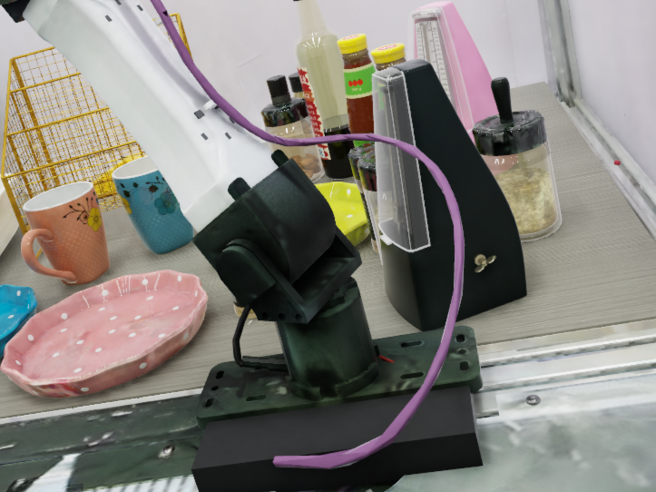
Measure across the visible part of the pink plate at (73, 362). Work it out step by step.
Real span ≈ 19.0 cm
Opposite edges: (4, 373), (208, 297)
Apparent span = sqrt((208 - 4)^2 + (373 - 297)^2) = 218 px
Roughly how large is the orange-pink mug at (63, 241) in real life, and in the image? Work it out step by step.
Real span ≈ 11.9 cm
Opposite edges: (55, 188), (70, 285)
Apparent span = sqrt((70 - 55)^2 + (285 - 188)^2) = 98 px
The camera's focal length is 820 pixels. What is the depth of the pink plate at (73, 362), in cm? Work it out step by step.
Distance = focal length * real span / apparent span = 820 * 19.0 / 218 = 71.5 cm
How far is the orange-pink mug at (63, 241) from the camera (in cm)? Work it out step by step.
Distance = focal length * real span / apparent span = 820 * 11.9 / 98 = 99.6 cm
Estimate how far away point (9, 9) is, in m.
0.569
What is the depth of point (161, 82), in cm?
54.4
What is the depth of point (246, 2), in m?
1.304
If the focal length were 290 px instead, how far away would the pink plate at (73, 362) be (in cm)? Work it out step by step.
Distance = focal length * real span / apparent span = 290 * 19.0 / 218 = 25.3 cm
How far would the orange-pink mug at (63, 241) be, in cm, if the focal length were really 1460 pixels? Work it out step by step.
Distance = focal length * real span / apparent span = 1460 * 11.9 / 98 = 177.3 cm
